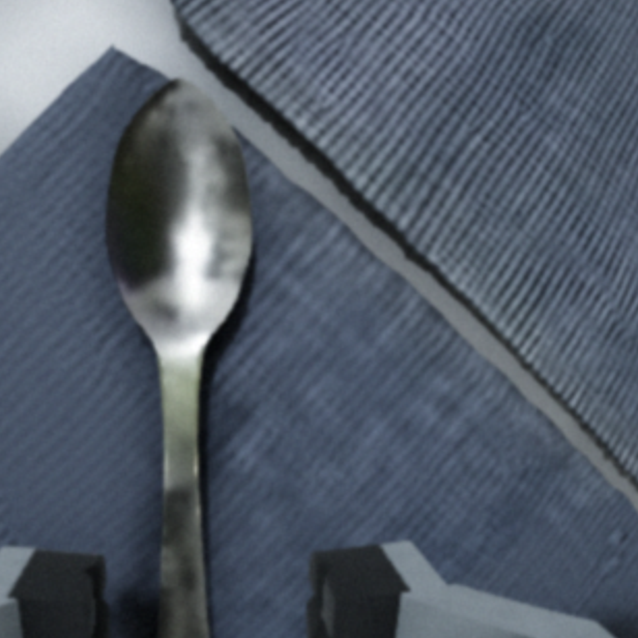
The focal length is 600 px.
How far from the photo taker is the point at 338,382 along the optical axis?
0.439 feet

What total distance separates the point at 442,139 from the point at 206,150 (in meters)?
0.058

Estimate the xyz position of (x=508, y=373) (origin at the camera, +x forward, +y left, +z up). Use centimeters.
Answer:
(14.6, -4.7, -1.4)

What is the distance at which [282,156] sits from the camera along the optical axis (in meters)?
0.136

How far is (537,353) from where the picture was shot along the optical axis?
0.145 metres

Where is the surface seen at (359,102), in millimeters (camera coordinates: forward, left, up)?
(136, -10, 50)

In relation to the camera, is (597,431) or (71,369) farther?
(597,431)

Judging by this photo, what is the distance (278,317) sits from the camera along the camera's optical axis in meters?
0.131

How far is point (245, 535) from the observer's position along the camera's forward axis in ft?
0.420

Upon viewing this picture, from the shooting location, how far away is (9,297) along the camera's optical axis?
4.65 inches

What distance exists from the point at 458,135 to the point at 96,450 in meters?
0.112

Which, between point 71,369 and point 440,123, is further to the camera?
point 440,123

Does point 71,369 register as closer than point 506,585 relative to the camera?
Yes

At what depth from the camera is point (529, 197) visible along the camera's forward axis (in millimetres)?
147

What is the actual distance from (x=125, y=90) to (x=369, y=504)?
0.109m

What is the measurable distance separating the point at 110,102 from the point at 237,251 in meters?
0.045

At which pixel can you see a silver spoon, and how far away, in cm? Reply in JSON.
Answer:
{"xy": [158, 206], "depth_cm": 12.3}

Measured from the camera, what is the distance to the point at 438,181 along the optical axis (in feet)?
0.460
